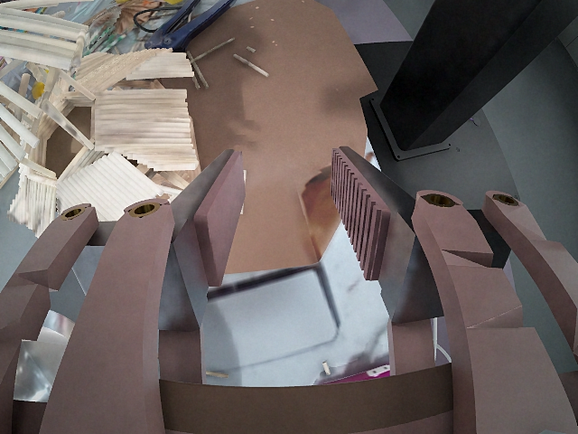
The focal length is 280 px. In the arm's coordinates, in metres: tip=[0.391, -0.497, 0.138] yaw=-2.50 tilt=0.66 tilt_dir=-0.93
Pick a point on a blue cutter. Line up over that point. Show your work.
Blue cutter: pixel (168, 40)
Where the gripper would land: (286, 231)
Offset right in the picture ~ -0.165 m
Offset up in the picture ~ 0.278 m
Picture right, in the arm's axes = (cos(yaw), sin(yaw)) = (cos(-2.50), sin(-2.50)) = (-0.801, -0.598)
Picture up, in the arm's axes = (-sin(yaw), cos(yaw)) = (0.598, -0.801)
Move = offset right * picture right + offset up * picture up = -0.165 * (-0.801, -0.598) + 0.278 * (0.598, -0.801) = (0.298, -0.124) m
Goal = tip + move = (0.391, -0.497) + (0.298, -0.124) = (0.689, -0.621) m
Length of the move = sqrt(0.298**2 + (-0.124)**2) = 0.323 m
Lined up already (within 0.02 m)? 0.323 >= 0.02, so no
